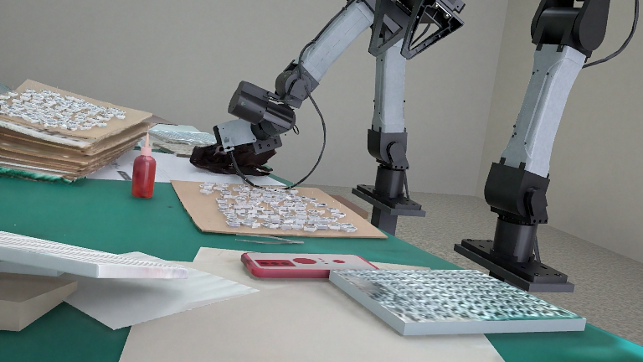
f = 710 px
Prompt: the depth at the red phone at column 280, row 265?
(1) 398 mm (2) 1816 mm (3) 851 mm
Response: 3

Prompt: In this picture, how far from the camera is the small white silver components at column 29, row 111?
(1) 388 mm (2) 591 mm (3) 902 mm (4) 1375 mm
Response: 4

Prompt: Is the point at column 575, row 38 or is the red plastic glue bottle at column 146, row 162 the farther one from the camera?
(1) the red plastic glue bottle at column 146, row 162 (2) the point at column 575, row 38
Response: 1

Prompt: Find the real distance, not the image one, between the small white silver components at column 29, row 111 and the red phone at column 280, row 265.
(1) 1127 mm (2) 773 mm
Response: 2

Prompt: I'd like the distance from the camera to the point at column 395, row 191.
(1) 884 mm (2) 1514 mm (3) 516 mm
Response: 2

Prompt: I want to know how far the point at column 200, row 306 is from the camera.
(1) 485 mm (2) 700 mm (3) 336 mm (4) 1010 mm
Response: 2

Prompt: Depth check: which is nearer the camera, the point at column 170, row 343 or the point at column 54, row 166?
(1) the point at column 54, row 166 (2) the point at column 170, row 343
Response: 2

Prompt: Report the point-to-point distance between the red plastic glue bottle at column 146, row 162 and the point at column 395, row 191.
(1) 827 mm (2) 543 mm
Response: 2

